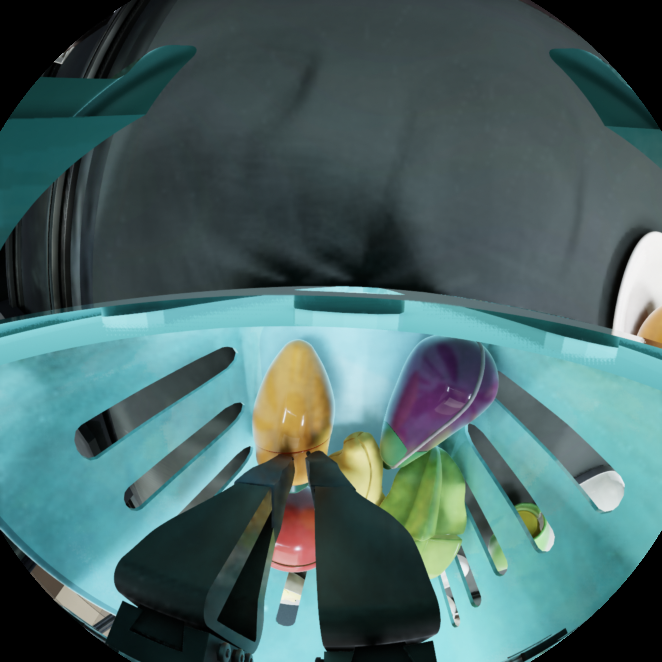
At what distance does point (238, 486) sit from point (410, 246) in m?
0.109

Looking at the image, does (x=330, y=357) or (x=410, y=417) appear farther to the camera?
(x=330, y=357)

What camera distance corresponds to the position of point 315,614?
0.106m

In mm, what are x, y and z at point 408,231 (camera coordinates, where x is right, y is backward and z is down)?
(32, -102, -41)

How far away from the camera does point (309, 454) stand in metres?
0.096

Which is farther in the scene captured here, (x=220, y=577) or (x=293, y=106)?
(x=293, y=106)

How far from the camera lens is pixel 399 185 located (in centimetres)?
9.7

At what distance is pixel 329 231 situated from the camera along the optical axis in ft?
0.352

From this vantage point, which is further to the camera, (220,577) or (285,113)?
(285,113)

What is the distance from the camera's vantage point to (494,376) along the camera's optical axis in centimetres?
8.3

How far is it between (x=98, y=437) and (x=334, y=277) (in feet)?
0.809

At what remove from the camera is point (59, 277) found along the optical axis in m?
0.133

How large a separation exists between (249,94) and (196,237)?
7.8cm

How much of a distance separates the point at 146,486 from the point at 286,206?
1.053 ft

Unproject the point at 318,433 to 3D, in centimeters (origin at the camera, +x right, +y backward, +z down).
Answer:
(-0.5, -10.1, 4.1)

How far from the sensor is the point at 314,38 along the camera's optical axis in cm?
7.4

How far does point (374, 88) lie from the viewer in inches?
3.22
